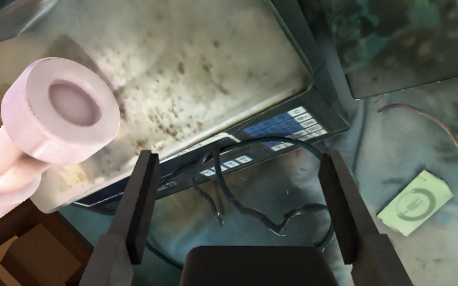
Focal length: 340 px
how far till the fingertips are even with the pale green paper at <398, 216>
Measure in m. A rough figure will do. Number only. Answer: 0.11
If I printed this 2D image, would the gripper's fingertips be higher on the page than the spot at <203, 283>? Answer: yes
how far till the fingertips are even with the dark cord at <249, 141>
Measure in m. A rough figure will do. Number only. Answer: 0.13
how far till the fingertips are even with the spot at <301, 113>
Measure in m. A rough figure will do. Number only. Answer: 0.13
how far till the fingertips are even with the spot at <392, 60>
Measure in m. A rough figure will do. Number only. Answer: 0.13
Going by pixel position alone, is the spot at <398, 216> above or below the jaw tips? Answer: below
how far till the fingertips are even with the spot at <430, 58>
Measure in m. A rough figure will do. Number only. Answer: 0.12
